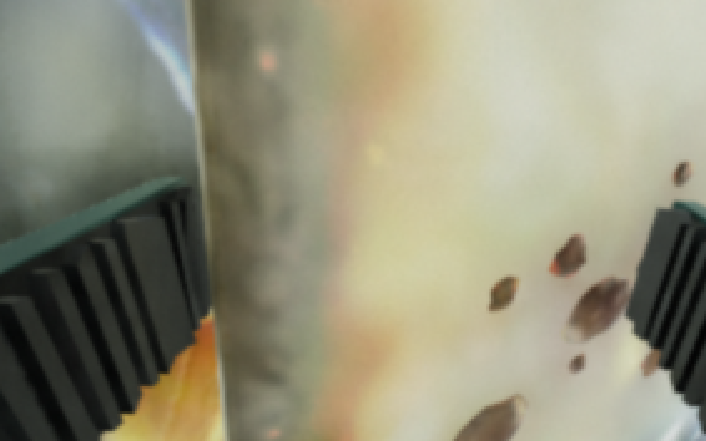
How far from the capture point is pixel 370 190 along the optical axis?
0.205 feet

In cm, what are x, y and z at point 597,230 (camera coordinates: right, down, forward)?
(5.7, 0.2, 8.9)

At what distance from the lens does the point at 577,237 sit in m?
0.09

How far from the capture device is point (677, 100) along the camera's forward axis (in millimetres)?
86

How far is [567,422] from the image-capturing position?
11.6 centimetres

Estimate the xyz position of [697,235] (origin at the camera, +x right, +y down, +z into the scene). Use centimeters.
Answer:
(5.2, 0.2, 5.5)

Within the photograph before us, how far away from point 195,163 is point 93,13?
0.088ft

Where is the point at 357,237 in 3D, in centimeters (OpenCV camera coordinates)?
(0.2, 0.3, 6.4)

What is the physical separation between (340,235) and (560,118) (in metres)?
0.04

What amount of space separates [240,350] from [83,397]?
1.8cm

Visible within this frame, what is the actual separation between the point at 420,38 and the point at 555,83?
0.03 m

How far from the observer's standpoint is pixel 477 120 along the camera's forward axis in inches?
2.61

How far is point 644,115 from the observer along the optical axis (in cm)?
8.3

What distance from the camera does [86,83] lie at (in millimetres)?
83

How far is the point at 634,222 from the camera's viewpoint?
9.5 cm

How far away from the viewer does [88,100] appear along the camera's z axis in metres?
0.08

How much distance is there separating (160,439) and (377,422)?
0.157ft

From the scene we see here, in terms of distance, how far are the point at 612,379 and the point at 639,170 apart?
0.241 feet
